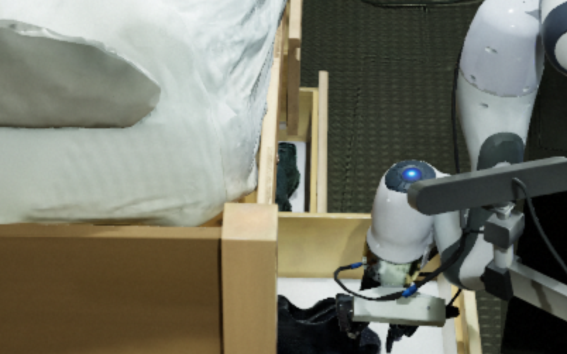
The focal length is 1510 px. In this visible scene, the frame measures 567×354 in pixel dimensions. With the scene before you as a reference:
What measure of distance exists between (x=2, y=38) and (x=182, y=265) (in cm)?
32.6

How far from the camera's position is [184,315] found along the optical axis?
1.77 metres

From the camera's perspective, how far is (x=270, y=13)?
1.85 meters

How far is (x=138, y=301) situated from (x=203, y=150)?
0.635ft

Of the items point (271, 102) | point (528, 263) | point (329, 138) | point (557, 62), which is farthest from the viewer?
point (329, 138)

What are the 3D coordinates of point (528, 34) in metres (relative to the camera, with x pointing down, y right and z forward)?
(-0.180, 0.308, 1.897)

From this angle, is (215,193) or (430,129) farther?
(430,129)

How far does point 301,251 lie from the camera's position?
260.0cm

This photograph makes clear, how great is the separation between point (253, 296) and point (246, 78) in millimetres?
254

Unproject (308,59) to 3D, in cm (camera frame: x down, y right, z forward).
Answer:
(-28.5, 6.0, 367.4)

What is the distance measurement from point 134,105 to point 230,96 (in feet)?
0.41

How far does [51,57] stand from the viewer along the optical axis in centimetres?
162.9

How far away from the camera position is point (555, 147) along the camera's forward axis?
8.805 feet

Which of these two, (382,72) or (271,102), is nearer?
(271,102)

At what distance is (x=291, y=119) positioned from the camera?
2.55m

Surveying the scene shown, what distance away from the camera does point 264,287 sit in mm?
1707

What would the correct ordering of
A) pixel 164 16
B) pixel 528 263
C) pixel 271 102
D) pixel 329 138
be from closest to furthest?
pixel 164 16
pixel 271 102
pixel 528 263
pixel 329 138

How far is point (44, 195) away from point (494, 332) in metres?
1.45

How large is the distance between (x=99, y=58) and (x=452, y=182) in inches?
16.75

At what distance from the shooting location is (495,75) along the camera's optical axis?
1.93 meters

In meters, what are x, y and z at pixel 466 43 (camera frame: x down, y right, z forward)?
(-0.174, 0.237, 1.955)

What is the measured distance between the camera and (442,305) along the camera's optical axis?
7.055 ft

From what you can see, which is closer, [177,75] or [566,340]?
[177,75]
